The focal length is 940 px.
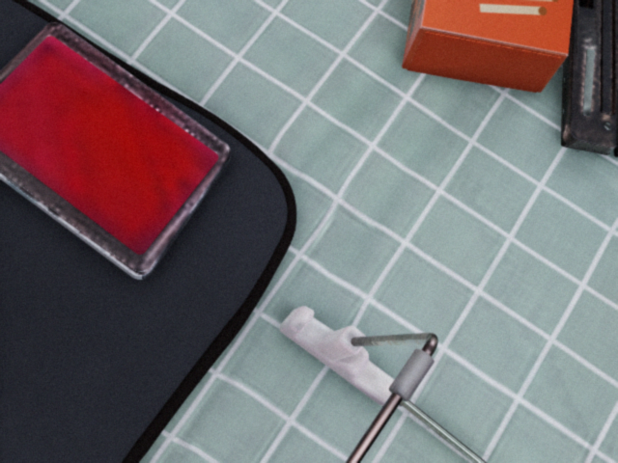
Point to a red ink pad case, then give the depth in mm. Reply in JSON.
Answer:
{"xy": [120, 154], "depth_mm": 493}

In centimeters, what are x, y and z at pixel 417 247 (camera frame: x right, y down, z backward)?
(5.9, 0.9, -51.4)

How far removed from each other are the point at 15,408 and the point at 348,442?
0.536 feet

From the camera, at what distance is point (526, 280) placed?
1.700ft

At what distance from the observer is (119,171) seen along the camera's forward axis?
0.490m

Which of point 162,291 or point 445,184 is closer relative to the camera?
point 162,291

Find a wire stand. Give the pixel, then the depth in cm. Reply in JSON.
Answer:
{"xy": [319, 339], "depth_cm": 47.7}

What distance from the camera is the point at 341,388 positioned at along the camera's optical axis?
19.05 inches

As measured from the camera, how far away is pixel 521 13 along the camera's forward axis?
0.517 m

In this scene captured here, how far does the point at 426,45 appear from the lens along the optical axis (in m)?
0.520

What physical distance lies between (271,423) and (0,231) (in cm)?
16.9

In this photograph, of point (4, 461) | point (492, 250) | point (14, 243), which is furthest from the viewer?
point (492, 250)

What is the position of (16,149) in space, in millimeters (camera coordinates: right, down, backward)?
(-151, -43, -486)

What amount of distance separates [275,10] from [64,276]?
0.199 metres

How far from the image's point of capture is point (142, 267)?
47.5cm

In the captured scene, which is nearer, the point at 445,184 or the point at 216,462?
the point at 216,462

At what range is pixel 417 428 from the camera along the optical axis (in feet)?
1.579

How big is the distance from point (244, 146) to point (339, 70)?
0.075m

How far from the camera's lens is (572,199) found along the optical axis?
1.763 ft
